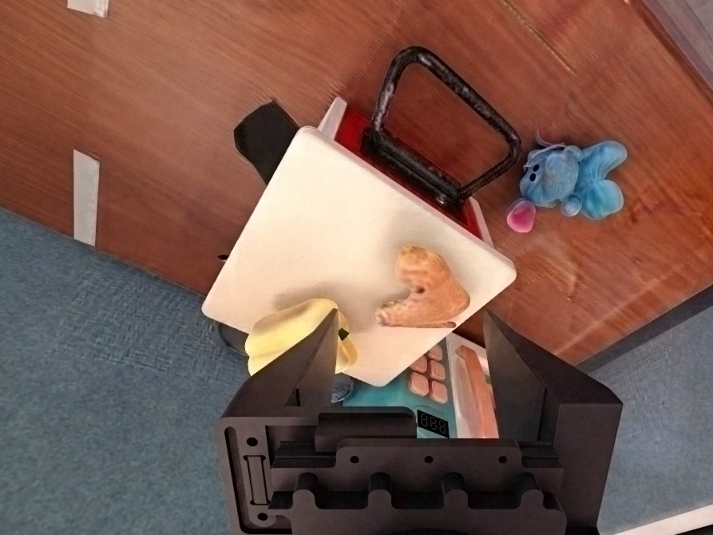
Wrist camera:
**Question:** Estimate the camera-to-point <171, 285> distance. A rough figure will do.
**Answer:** The camera is separated from point <171, 285> by 0.38 meters.

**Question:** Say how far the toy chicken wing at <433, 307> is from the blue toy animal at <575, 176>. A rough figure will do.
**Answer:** Measured in 3D, the distance from the toy chicken wing at <433, 307> to the blue toy animal at <575, 176> is 0.13 meters.

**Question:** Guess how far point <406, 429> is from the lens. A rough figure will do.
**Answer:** From where the picture was taken, point <406, 429> is about 0.10 meters away.

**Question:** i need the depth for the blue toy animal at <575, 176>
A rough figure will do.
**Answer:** The distance between the lens and the blue toy animal at <575, 176> is 0.22 meters.

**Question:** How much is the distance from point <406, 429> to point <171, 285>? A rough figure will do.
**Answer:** In the real scene, point <406, 429> and point <171, 285> are separated by 0.34 meters, point to point.

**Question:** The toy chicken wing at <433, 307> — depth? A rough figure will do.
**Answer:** Along the camera's viewing axis, the toy chicken wing at <433, 307> is 0.20 meters out.

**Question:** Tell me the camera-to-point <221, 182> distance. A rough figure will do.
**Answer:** The depth of point <221, 182> is 0.30 meters.

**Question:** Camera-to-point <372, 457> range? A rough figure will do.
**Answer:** The z-distance from the camera to point <372, 457> is 0.10 meters.

